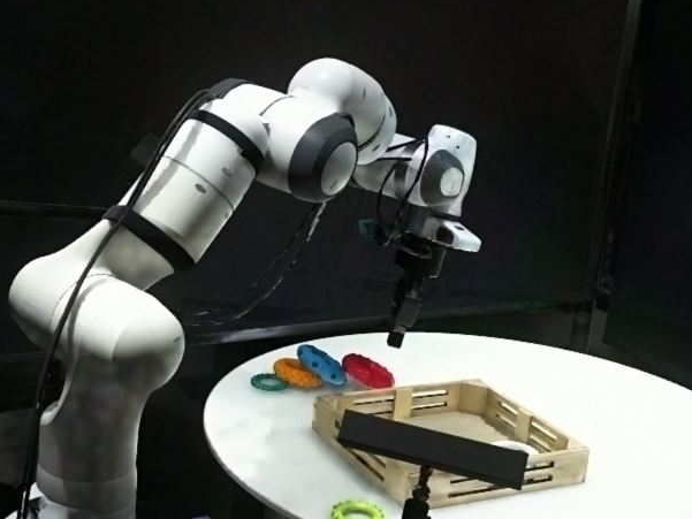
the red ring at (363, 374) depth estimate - 1.94 metres
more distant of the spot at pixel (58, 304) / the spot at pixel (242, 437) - the spot at pixel (242, 437)
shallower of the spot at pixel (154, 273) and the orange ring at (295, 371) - the spot at pixel (154, 273)
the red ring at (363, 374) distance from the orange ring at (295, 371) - 0.11 metres
